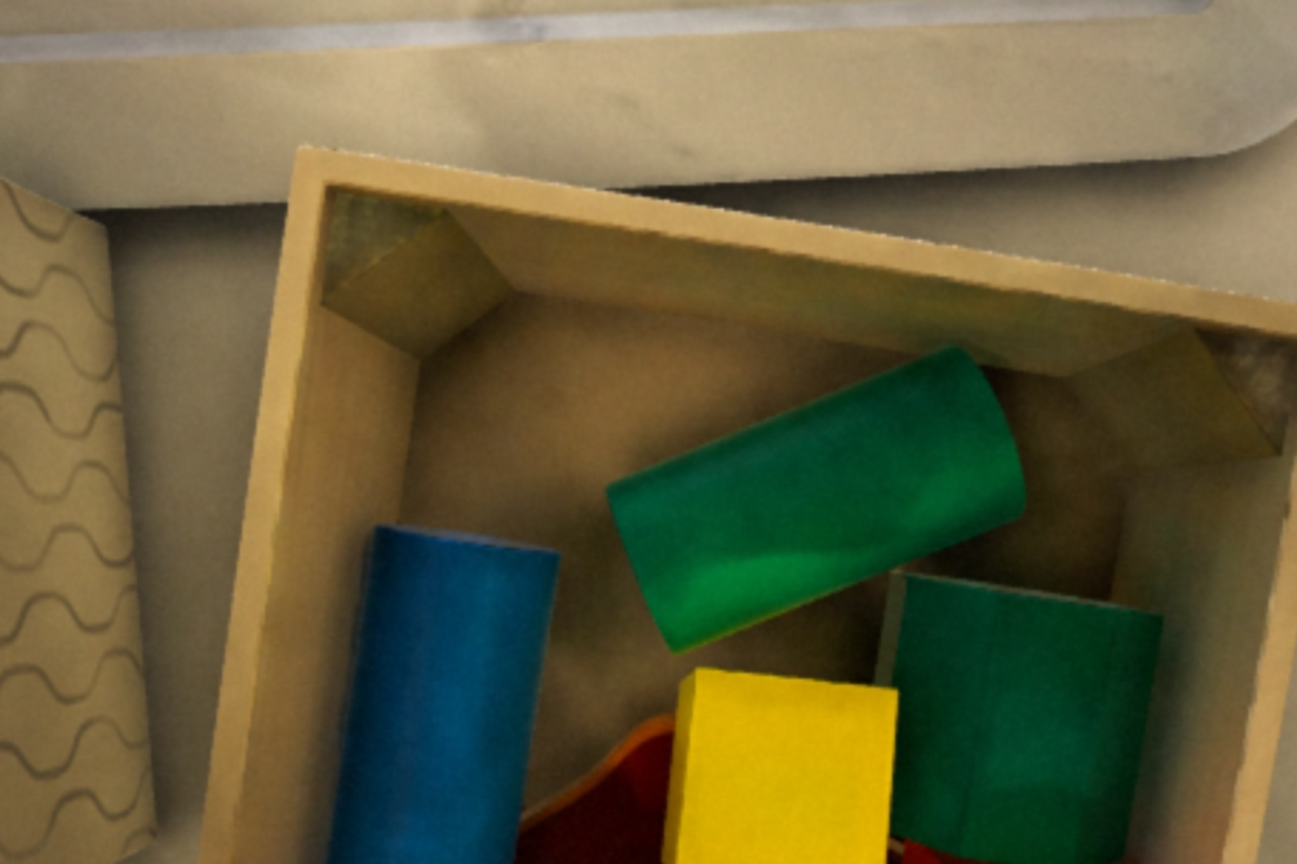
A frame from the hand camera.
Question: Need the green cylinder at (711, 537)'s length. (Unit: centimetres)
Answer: 5.9 centimeters

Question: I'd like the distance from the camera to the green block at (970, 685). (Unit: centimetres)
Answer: 16.9 centimeters

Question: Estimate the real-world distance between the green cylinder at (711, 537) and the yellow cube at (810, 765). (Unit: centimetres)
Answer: 3.6 centimeters

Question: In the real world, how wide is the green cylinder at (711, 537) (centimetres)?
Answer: 2.9 centimeters

